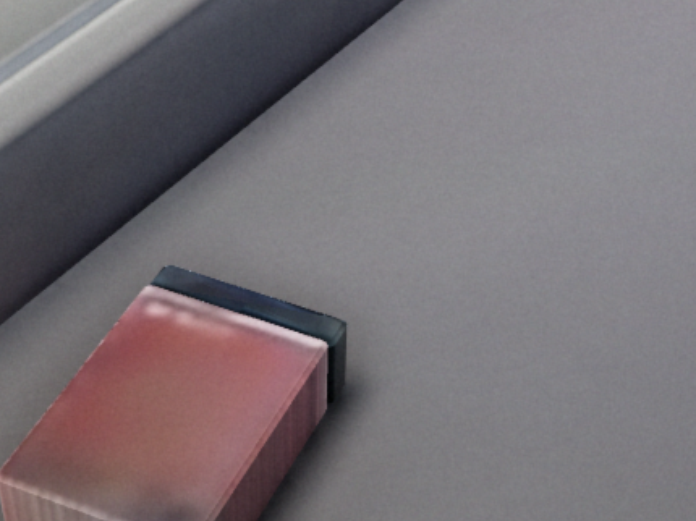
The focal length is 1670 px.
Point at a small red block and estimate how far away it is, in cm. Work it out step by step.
Position in the image: (175, 452)
Endpoints: (79, 369), (273, 493)
Size in pixels = √((273 - 79)² + (493 - 369)²) = 230 px
Physical size ≈ 2.8 cm
Depth = focal length × physical size / size in pixels = 1670 × 2.8 / 230 = 20.3 cm
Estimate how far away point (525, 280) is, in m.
0.237
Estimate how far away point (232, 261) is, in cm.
23.8
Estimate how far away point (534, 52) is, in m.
0.276
